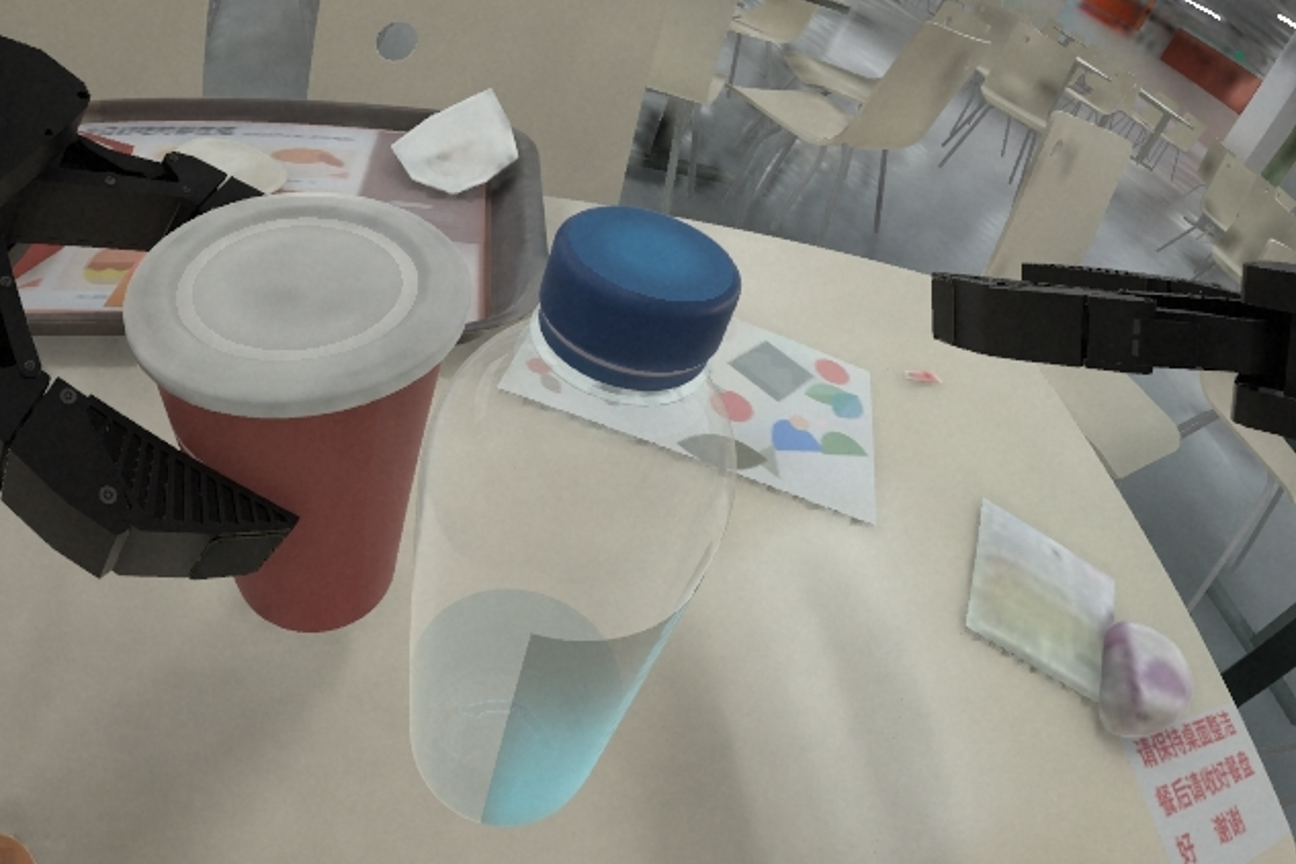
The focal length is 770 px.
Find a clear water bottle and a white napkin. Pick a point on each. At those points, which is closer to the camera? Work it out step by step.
Clear water bottle: pixel (543, 553), depth: about 12.8 cm
White napkin: pixel (441, 146), depth: about 47.3 cm
Depths: 12.8 < 47.3
Closer to the camera: clear water bottle
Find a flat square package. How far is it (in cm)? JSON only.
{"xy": [1012, 596], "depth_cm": 40.7}
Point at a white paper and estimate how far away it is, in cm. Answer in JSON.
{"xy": [1208, 832], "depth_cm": 35.7}
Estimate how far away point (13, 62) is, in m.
0.123
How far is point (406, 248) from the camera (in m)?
0.188
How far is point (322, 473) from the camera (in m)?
0.172
